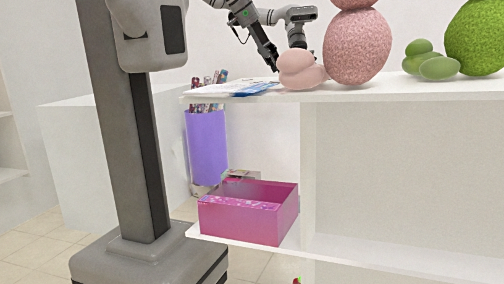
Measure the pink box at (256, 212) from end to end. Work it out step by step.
True span ≈ 32.6 cm
Opposite edges: (197, 207), (297, 216)
Span in the image = √((297 - 197)² + (216 - 207)²) = 100 px
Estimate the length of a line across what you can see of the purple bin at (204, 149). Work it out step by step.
True span ≈ 28.8 cm
Opposite edges: (187, 148), (227, 144)
Span in the image = √((227 - 187)² + (148 - 144)²) = 40 px
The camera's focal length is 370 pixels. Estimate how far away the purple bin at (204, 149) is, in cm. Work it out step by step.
Depth = focal length · true span / span in the image = 370 · 28.8 / 40 = 266.4 cm
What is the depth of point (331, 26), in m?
0.770
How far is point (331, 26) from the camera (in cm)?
77.2
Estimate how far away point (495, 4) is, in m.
0.717
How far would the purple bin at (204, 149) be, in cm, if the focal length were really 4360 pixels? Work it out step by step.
Depth = focal length · true span / span in the image = 4360 · 28.8 / 40 = 3139.2 cm
